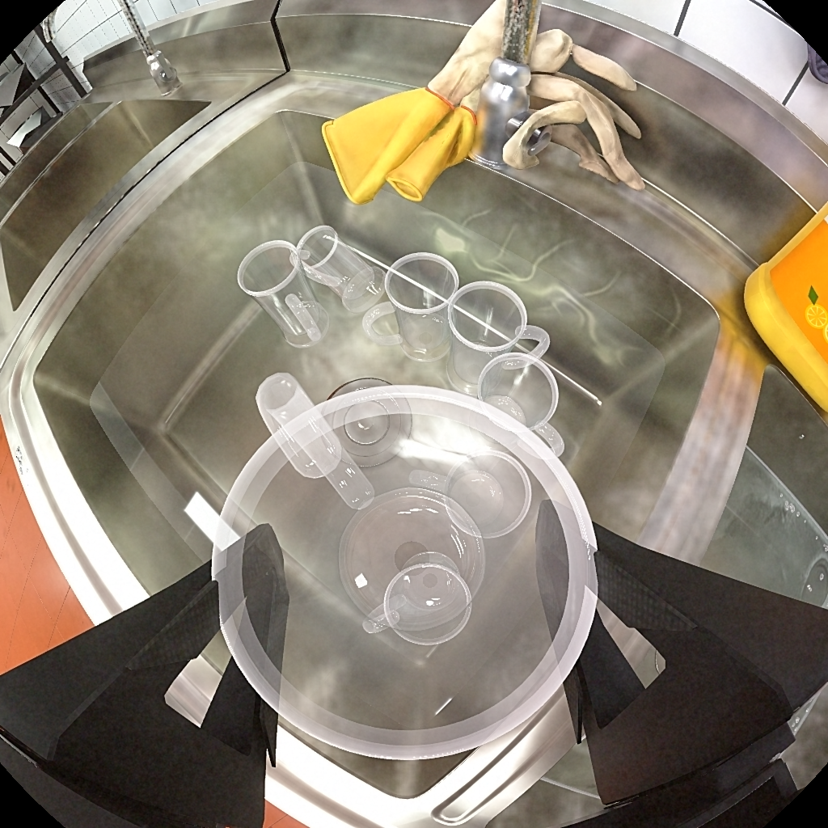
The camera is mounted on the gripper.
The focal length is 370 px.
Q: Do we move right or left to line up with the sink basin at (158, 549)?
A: Hmm, left.
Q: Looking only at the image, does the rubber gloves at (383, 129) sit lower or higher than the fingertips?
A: In the image, the rubber gloves at (383, 129) appears higher than the fingertips.
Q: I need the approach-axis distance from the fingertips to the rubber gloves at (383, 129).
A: 27.5 cm.
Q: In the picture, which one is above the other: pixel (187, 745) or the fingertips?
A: In the picture, the fingertips are above pixel (187, 745).
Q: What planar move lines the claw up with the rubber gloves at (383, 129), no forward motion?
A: Jog 0.8 cm to the left and 18.0 cm up.
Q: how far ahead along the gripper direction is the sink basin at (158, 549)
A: It's 11.0 cm.
